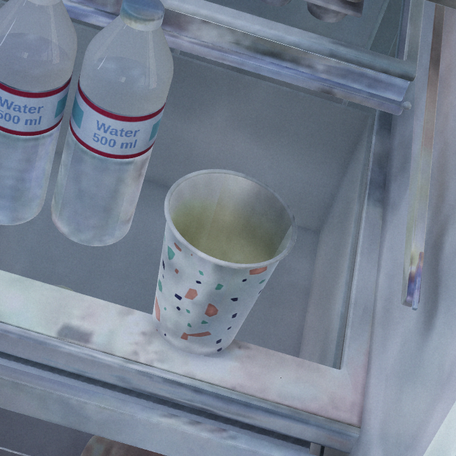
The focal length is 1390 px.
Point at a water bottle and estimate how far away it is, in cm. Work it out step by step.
Position in the image: (99, 147)
Edge pixels: (69, 121), (154, 143)
Span in pixels = sqrt((154 - 69)^2 + (143 - 121)^2) = 88 px
Actual span ≈ 6.1 cm
Distance = focal length * actual span / span in pixels = 1390 * 6.1 / 88 = 96.4 cm
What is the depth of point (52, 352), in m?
0.967
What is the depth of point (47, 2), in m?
0.903
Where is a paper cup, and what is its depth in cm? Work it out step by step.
Position in the image: (229, 232)
Edge pixels: (157, 332), (256, 179)
Span in pixels = sqrt((256 - 157)^2 + (332 - 179)^2) = 182 px
Actual span ≈ 13.0 cm
Distance = focal length * actual span / span in pixels = 1390 * 13.0 / 182 = 99.3 cm
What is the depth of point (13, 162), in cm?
98.0
